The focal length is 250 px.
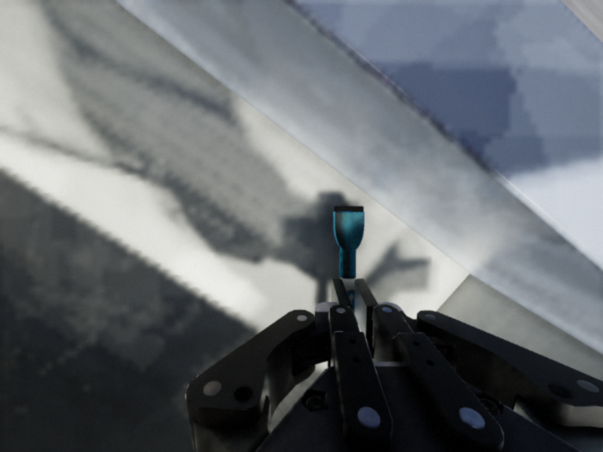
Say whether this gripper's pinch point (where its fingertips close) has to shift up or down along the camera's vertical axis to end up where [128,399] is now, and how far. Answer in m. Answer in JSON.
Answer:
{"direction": "down", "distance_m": 0.102}

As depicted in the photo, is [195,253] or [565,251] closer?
[565,251]

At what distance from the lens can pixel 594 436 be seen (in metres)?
0.067

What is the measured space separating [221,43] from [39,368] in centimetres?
28.7

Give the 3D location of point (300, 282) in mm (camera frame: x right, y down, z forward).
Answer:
(-1, 43, 187)

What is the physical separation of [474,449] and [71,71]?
261 mm

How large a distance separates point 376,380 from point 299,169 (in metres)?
0.132

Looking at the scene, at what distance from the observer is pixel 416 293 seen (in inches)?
7.47

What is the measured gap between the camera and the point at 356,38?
0.029m

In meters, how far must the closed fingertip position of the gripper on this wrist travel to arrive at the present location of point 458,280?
0.093

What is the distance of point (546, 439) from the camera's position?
0.062m

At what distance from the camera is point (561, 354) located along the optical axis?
0.115 metres

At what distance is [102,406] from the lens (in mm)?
208

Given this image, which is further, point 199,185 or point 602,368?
point 199,185

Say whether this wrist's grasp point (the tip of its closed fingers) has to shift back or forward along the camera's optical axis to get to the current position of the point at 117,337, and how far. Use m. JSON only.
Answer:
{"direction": "forward", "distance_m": 0.032}

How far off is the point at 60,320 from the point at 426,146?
273mm

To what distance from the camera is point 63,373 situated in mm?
201

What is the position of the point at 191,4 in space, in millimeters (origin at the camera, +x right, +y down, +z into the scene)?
(-24, -48, 53)

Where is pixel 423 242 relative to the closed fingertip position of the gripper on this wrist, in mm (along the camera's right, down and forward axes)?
(60, -32, 18)

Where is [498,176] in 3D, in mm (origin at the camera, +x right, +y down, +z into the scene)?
(26, -6, 32)

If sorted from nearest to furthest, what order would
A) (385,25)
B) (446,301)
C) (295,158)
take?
(385,25) < (295,158) < (446,301)

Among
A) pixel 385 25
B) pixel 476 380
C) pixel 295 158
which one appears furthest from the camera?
pixel 295 158

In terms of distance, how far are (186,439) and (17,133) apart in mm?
270

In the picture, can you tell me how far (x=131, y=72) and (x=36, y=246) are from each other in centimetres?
14.4

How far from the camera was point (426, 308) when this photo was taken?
0.631ft

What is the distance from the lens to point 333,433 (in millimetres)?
63

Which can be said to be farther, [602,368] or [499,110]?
[602,368]
